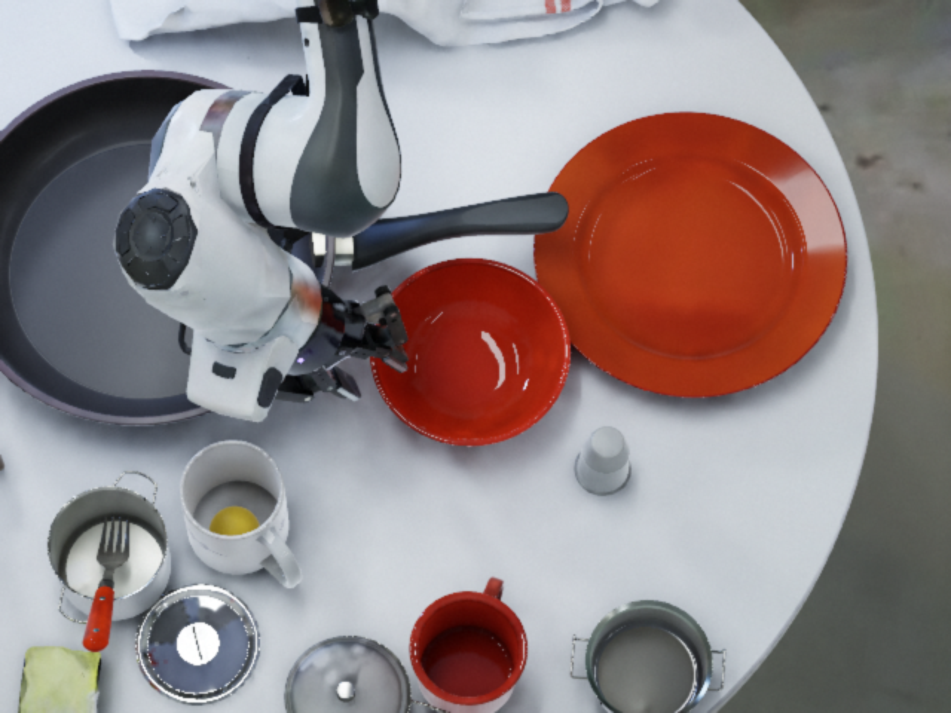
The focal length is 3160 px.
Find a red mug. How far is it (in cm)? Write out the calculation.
Pixel: (473, 652)
Edge pixels: (416, 675), (525, 631)
Size in the image = √((525 − 416)² + (675 − 631)²) = 118 px
Real size ≈ 9.1 cm
Distance from the camera = focal length × real size ÷ size in the image = 3160 × 9.1 ÷ 118 = 243.7 cm
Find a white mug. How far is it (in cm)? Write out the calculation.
Pixel: (211, 467)
Edge pixels: (187, 528), (286, 508)
Size in the image = √((286 − 187)² + (528 − 508)²) = 101 px
Real size ≈ 7.9 cm
Distance from the camera = focal length × real size ÷ size in the image = 3160 × 7.9 ÷ 101 = 247.2 cm
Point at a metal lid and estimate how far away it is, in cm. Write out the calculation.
Pixel: (213, 655)
Edge pixels: (135, 644), (261, 644)
Size in the image = 261 − 135 = 126 px
Real size ≈ 10.0 cm
Distance from the camera = focal length × real size ÷ size in the image = 3160 × 10.0 ÷ 126 = 250.8 cm
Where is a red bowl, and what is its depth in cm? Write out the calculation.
Pixel: (452, 320)
Edge pixels: (444, 442), (502, 262)
Size in the image = √((502 − 444)² + (442 − 262)²) = 189 px
Real size ≈ 16.1 cm
Distance from the camera = focal length × real size ÷ size in the image = 3160 × 16.1 ÷ 189 = 269.2 cm
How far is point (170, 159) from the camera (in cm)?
226.2
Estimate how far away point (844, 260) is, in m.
2.604
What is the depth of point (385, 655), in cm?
248.8
